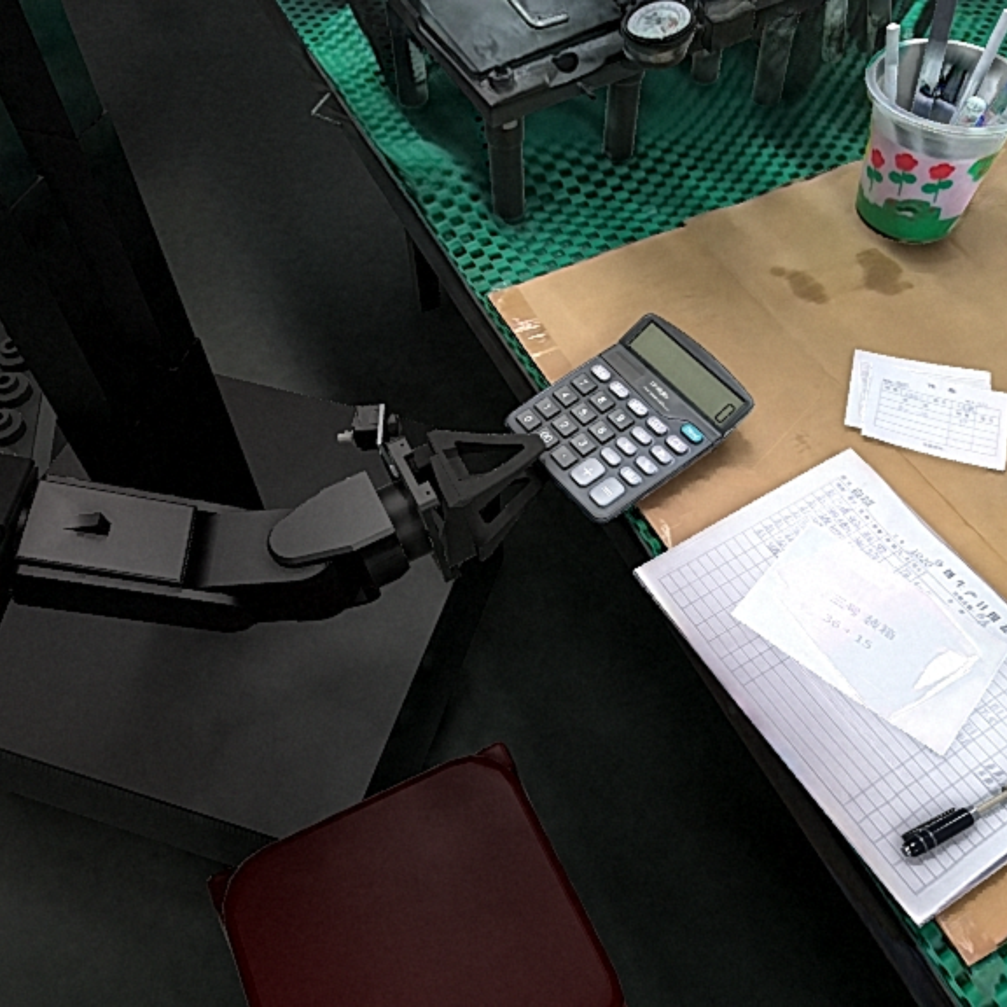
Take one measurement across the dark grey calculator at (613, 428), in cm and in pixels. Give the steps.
Real size ≈ 15.2 cm
Endpoints: (549, 476), (714, 356)
Size in the image = √((714 − 549)² + (476 − 356)²) = 204 px
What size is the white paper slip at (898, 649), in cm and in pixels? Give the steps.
Real size ≈ 14.9 cm
Endpoints: (769, 567), (978, 700)
Size in the image = √((978 − 769)² + (700 − 567)²) = 248 px
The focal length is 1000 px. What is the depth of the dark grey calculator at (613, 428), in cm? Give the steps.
Depth = focal length × real size / size in the image = 1000 × 15.2 / 204 = 74.5 cm
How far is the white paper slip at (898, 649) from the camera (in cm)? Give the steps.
Depth = focal length × real size / size in the image = 1000 × 14.9 / 248 = 60.1 cm
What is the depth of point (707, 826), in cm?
134.3
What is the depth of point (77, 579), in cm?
63.0
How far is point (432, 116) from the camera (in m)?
1.001
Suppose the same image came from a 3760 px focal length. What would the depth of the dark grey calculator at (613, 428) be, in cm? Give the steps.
Depth = focal length × real size / size in the image = 3760 × 15.2 / 204 = 280.2 cm
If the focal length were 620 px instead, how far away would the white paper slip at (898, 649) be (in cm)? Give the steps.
Depth = focal length × real size / size in the image = 620 × 14.9 / 248 = 37.2 cm
